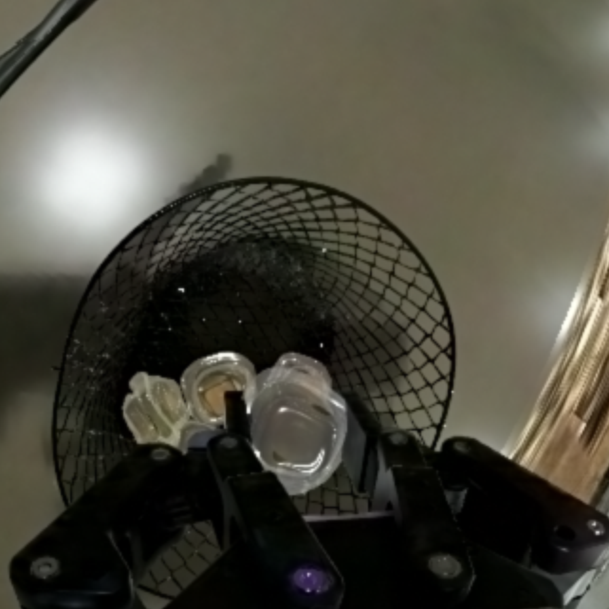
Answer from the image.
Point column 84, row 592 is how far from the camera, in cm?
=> Looks like 6 cm.
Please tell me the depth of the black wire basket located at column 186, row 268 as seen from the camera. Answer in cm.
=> Approximately 27 cm.
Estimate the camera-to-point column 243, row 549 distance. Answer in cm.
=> Roughly 8 cm from the viewpoint.
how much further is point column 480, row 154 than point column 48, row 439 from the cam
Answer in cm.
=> I'd say 7 cm.
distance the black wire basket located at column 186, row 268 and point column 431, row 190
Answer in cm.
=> roughly 18 cm
